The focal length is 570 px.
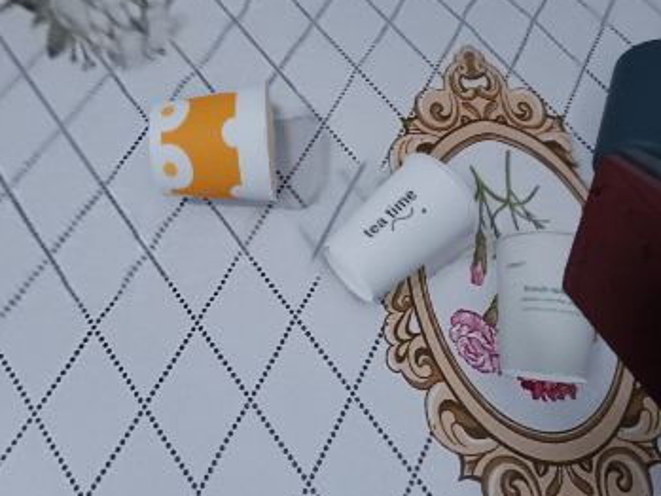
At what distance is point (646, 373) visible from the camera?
67 millimetres

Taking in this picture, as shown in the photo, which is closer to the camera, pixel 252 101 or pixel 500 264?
pixel 252 101

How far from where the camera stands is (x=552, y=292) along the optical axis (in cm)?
35.8

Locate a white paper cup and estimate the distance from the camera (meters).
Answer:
(421, 224), 0.366 meters

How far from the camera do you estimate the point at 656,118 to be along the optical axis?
1.367ft

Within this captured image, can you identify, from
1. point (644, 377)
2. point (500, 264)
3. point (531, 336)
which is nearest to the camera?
point (644, 377)

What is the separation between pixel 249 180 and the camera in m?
0.369

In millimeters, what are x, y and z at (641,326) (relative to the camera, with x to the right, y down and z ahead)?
(36, 9, 69)

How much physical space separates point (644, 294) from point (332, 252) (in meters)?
0.329

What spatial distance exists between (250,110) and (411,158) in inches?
4.55

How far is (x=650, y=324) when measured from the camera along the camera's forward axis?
67 mm

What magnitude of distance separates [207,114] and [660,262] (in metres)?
0.329

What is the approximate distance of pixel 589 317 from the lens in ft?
0.262

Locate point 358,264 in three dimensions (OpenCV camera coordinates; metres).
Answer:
(0.017, 0.010, 0.359)

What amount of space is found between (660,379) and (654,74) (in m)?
0.445

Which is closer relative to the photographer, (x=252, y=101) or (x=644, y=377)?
(x=644, y=377)

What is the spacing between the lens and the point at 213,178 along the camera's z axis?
368 mm

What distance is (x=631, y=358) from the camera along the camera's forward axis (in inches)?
2.77
